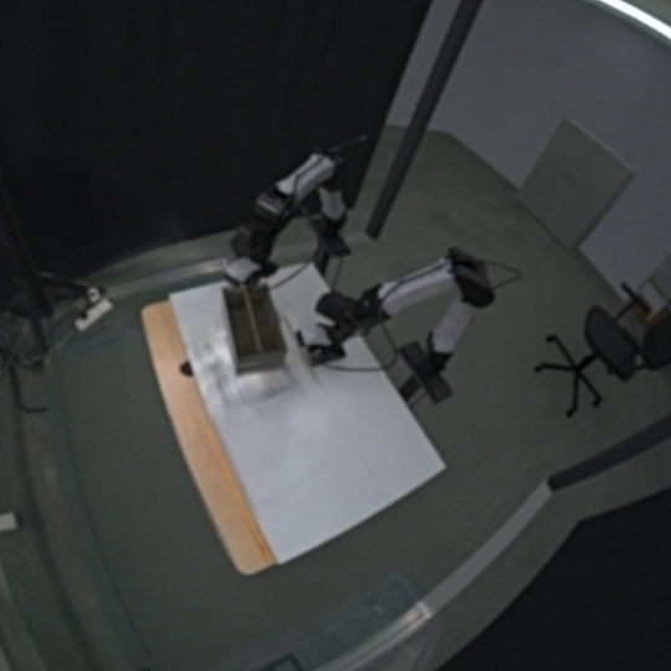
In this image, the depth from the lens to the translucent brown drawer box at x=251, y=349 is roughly 33.5 inches.
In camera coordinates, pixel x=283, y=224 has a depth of 30.5 inches.
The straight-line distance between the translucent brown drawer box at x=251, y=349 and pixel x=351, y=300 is 10.6 inches.
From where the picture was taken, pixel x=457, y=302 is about 31.0 inches away.
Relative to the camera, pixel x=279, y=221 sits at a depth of 30.5 inches.
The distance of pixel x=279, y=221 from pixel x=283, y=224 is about 0.4 inches.
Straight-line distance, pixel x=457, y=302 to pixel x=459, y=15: 59.7 inches.
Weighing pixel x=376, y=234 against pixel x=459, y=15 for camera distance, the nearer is pixel x=459, y=15.
